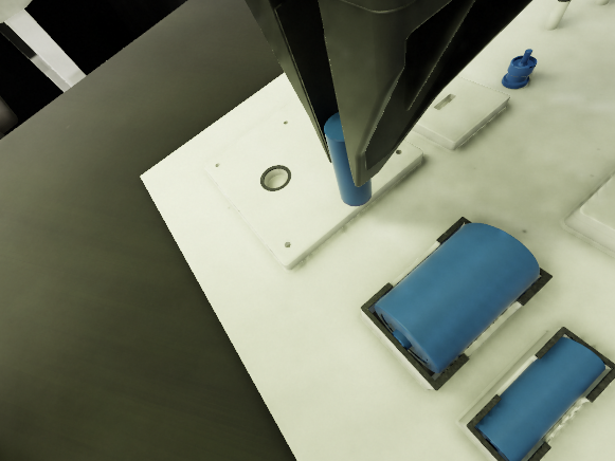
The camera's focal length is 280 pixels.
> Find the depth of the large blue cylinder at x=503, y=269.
10.7 centimetres
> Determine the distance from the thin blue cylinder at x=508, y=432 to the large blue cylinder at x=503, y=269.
5.6 centimetres
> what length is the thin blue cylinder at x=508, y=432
5.0 centimetres
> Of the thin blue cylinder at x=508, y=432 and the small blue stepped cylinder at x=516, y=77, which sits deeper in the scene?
the small blue stepped cylinder
